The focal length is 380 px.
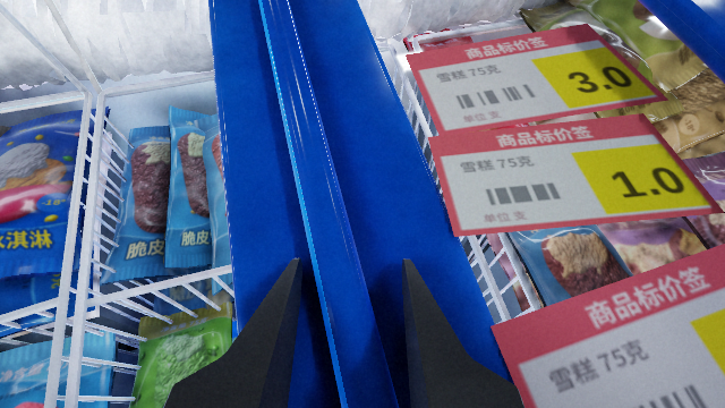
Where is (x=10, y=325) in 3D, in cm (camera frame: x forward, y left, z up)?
(24.7, 23.0, -8.0)

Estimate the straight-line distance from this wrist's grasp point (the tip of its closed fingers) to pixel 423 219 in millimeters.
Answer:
21

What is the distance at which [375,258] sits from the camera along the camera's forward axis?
88 mm

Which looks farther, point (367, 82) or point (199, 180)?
point (199, 180)

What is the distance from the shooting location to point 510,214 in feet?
0.304

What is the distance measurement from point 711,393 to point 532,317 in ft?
0.117

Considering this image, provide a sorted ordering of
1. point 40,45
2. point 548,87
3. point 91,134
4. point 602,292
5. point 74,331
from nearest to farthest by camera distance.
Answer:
point 602,292, point 548,87, point 74,331, point 40,45, point 91,134

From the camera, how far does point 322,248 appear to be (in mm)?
79

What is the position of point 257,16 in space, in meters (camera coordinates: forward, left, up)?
(0.134, 0.037, 0.067)

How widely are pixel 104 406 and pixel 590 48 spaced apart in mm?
339

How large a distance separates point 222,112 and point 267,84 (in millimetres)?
16

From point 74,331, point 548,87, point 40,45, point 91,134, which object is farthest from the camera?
point 91,134

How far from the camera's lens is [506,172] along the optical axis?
3.89 inches

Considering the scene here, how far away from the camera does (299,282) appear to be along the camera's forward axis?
82 mm

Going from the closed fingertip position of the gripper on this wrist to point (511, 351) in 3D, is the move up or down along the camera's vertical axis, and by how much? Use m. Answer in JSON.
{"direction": "down", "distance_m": 0.018}

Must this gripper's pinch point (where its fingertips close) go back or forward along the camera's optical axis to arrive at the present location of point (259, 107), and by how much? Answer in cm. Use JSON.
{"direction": "forward", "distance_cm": 2.6}

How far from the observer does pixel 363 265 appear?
3.42 inches

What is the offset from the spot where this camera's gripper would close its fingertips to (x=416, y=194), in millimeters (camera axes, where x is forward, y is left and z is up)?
(12, -16, 15)

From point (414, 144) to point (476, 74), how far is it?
1.36 inches

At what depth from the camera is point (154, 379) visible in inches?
11.03

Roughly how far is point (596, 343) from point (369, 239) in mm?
53

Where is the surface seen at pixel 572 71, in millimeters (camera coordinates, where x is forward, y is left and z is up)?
(118, -66, 41)

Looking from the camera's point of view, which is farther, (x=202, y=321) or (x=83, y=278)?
(x=202, y=321)

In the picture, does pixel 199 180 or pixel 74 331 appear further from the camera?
pixel 199 180

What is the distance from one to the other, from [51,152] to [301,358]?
0.339 meters

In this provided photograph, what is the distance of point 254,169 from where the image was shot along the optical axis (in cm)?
10.0

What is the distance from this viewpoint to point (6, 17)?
0.877ft
